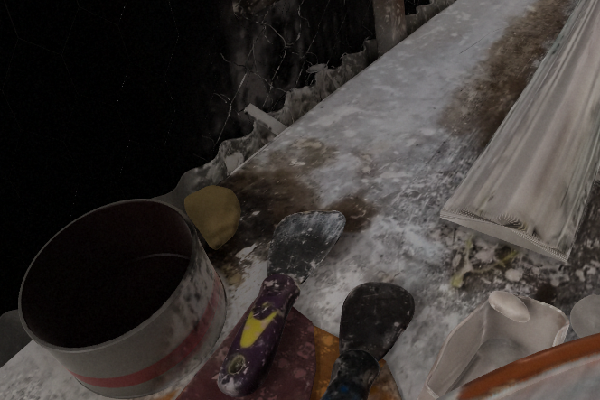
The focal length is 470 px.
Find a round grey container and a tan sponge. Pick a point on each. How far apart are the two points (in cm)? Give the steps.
Round grey container: at (132, 317), depth: about 40.2 cm
Tan sponge: at (211, 209), depth: about 45.9 cm
Gap in the image plane: about 12.1 cm
Depth gap = 45.9 - 40.2 = 5.7 cm
Total distance = sqrt(gap in the image plane^2 + depth gap^2) = sqrt(12.1^2 + 5.7^2) = 13.4 cm
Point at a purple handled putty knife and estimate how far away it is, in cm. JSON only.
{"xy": [293, 242], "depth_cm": 44.3}
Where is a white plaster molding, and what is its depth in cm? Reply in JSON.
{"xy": [515, 206], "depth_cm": 39.6}
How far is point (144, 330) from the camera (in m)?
0.30
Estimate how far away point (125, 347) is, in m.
0.30
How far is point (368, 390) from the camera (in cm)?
30.8
